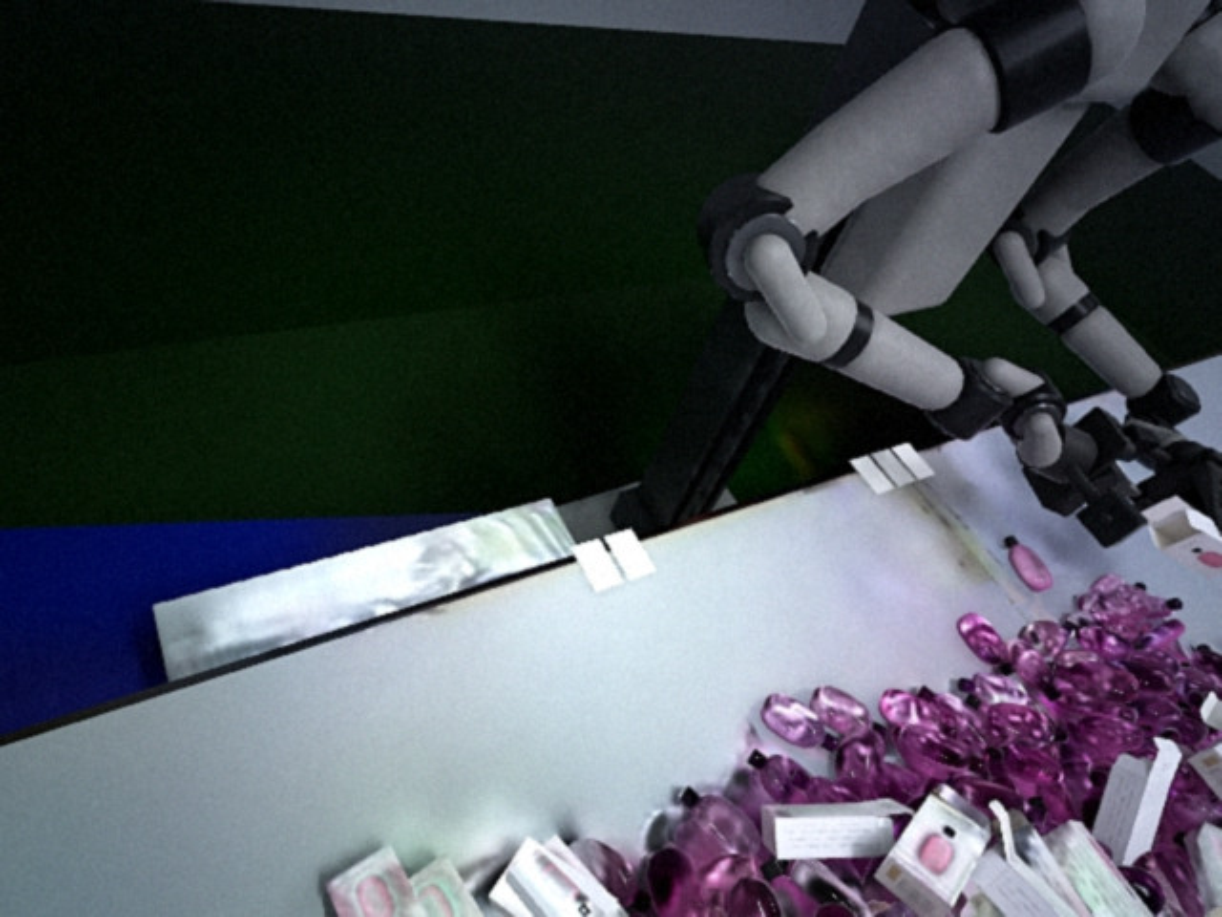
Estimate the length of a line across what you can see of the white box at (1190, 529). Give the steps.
Real span ≈ 5.5 cm
Edges: (1172, 557), (1201, 513)
Apparent span = √((1201 − 1172)² + (557 − 513)²) = 53 px
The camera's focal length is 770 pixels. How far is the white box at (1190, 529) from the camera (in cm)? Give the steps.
Depth = focal length × real span / apparent span = 770 × 5.5 / 53 = 79.9 cm
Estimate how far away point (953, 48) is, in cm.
53.8
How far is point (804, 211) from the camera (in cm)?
58.4
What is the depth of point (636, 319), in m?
2.278
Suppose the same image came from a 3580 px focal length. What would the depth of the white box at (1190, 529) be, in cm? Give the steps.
Depth = focal length × real span / apparent span = 3580 × 5.5 / 53 = 371.5 cm
